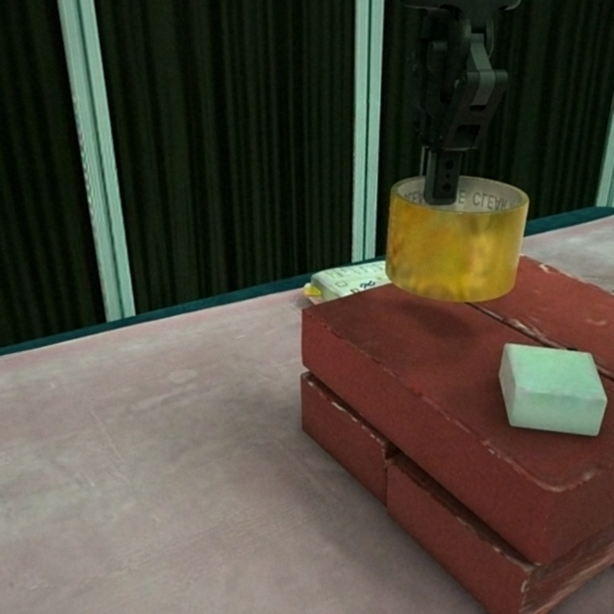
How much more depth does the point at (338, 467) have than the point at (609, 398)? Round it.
11 centimeters
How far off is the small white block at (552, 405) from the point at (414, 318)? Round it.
14 centimeters
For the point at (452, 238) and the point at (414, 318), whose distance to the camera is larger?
the point at (414, 318)
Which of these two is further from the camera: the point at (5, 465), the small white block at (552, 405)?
the point at (5, 465)
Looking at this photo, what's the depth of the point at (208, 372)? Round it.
63 centimeters
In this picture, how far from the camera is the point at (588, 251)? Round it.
92 centimeters
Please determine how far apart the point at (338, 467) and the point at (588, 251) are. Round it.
61 centimeters
